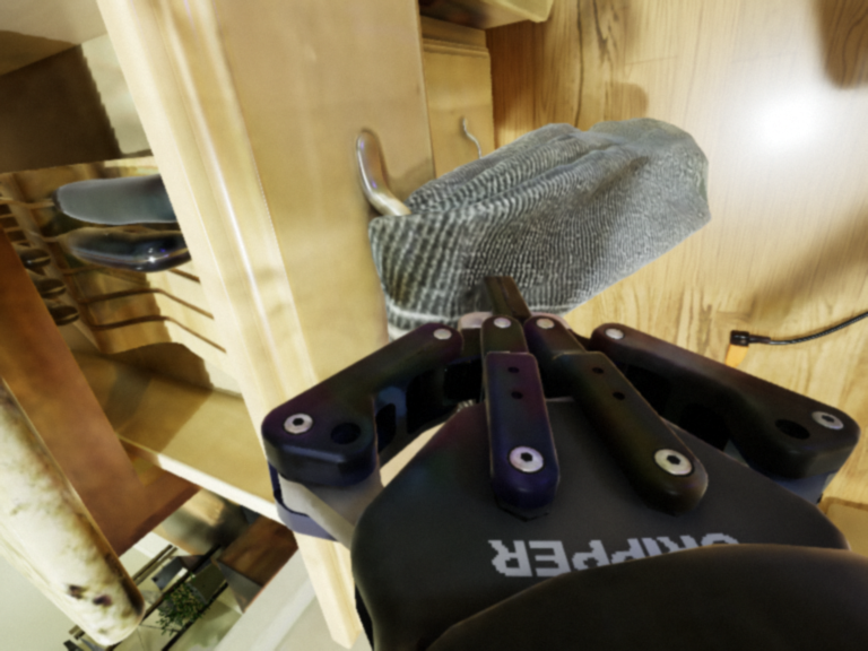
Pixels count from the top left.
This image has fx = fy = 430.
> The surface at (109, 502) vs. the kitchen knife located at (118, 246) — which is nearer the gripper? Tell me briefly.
Closest is the kitchen knife located at (118, 246).
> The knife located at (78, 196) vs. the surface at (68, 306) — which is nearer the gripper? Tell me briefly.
Closest is the knife located at (78, 196).
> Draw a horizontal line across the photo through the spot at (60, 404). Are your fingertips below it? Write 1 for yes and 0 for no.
0.
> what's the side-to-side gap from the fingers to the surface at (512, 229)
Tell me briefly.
Just about 0.5 inches to the right.
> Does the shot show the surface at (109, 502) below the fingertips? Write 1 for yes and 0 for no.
1.
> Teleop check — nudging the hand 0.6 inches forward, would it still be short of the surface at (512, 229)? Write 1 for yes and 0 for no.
1
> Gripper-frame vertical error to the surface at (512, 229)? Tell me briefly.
That's 0.7 inches up, gripper frame.
